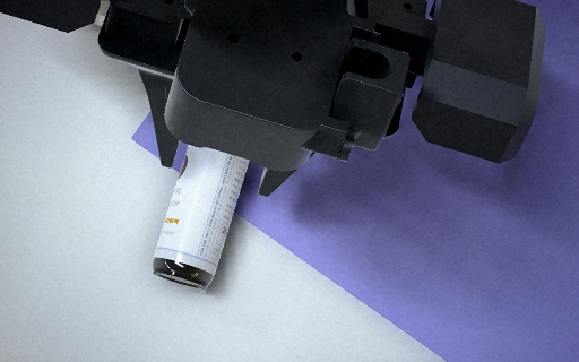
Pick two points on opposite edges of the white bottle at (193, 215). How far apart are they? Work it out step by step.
Physical size ≈ 2.4 cm
Opposite edges: (168, 207), (229, 226)
Size in the image = √((229 - 168)² + (226 - 207)²) = 64 px
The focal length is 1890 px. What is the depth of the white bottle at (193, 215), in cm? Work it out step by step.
Depth = focal length × physical size / size in the image = 1890 × 2.4 / 64 = 70.9 cm
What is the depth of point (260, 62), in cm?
57.0
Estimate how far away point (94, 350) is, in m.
0.71
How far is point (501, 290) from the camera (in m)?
0.74
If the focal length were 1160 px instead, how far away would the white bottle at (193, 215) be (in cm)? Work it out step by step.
Depth = focal length × physical size / size in the image = 1160 × 2.4 / 64 = 43.5 cm
